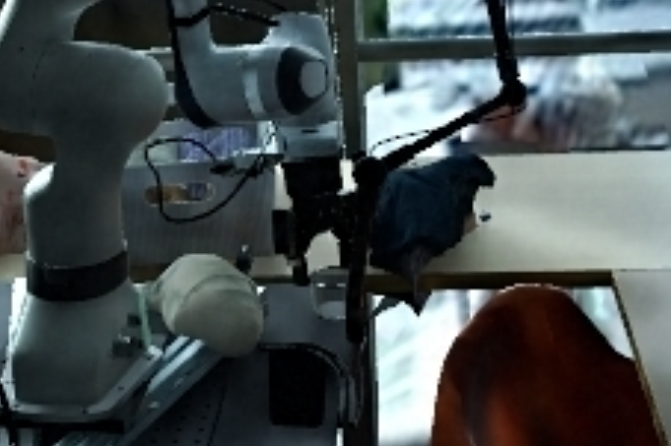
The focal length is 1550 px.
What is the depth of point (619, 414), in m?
2.062
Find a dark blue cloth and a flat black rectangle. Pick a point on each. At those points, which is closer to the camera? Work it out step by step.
Dark blue cloth: at (418, 223), depth ≈ 210.8 cm
Flat black rectangle: at (291, 403), depth ≈ 179.2 cm
Compare the depths: 179.2 < 210.8
Answer: flat black rectangle
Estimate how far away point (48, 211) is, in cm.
172.1
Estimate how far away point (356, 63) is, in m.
2.584
